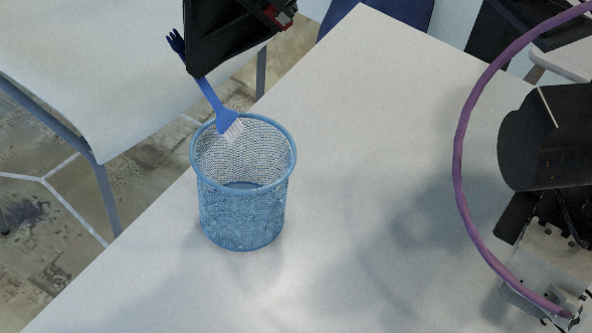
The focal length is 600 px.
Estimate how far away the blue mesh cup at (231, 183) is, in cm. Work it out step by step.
Physical span ≈ 8.3 cm
Opposite edges: (198, 189), (291, 173)
Span in the image = √((291 - 198)² + (189 - 173)²) = 94 px
Distance = focal length × physical span / span in the image = 600 × 8.3 / 94 = 53.0 cm
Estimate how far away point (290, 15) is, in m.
0.385
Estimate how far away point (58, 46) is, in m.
1.164
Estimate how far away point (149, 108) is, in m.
1.101
